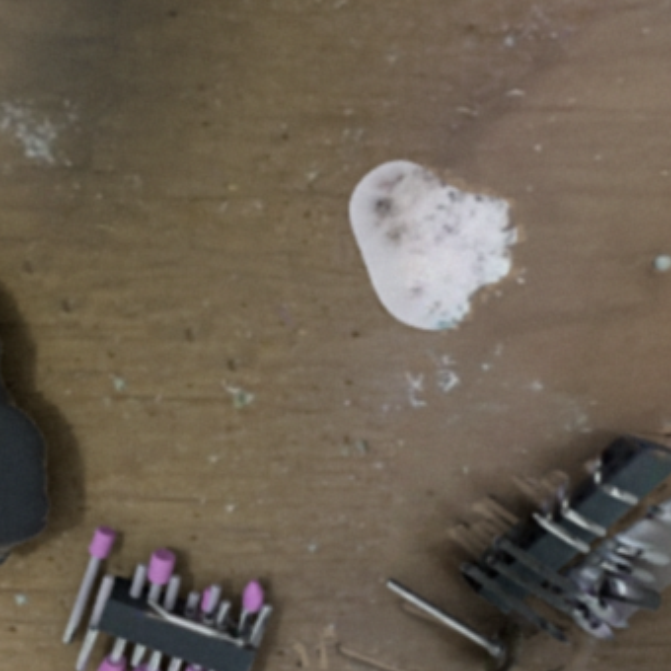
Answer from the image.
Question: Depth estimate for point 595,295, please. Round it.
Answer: ~19 cm

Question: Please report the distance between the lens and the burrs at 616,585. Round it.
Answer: ~19 cm

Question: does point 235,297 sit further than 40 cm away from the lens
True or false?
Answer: False

